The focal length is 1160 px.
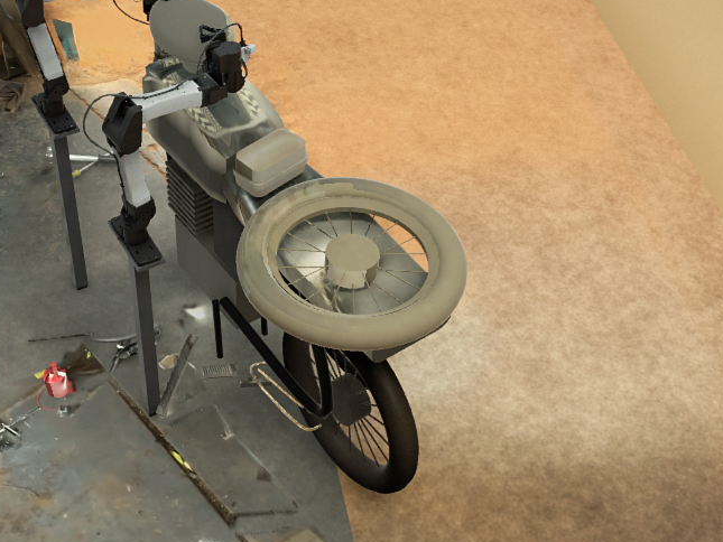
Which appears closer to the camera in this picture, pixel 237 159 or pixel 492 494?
pixel 237 159

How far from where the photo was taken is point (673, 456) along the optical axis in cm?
370.2

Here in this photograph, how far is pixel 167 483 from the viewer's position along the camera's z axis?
3496 millimetres

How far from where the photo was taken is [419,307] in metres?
2.756

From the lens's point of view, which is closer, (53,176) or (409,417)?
(409,417)

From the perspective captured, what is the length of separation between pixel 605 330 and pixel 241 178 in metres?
1.582

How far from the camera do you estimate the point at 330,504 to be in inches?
137.24

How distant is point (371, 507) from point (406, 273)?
0.889 metres

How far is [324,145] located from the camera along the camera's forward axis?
4653 mm

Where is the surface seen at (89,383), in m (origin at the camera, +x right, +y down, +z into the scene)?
(-0.885, 0.366, 3.736)

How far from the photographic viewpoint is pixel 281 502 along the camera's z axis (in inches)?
136.96

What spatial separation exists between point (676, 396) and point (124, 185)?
6.512ft

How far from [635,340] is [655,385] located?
0.197 m

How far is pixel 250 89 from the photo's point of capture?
10.806 feet

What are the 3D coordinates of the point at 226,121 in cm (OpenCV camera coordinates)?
(-37.2, -41.4, 318.9)

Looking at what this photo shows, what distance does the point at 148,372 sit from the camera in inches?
138.00

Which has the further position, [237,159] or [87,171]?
[87,171]
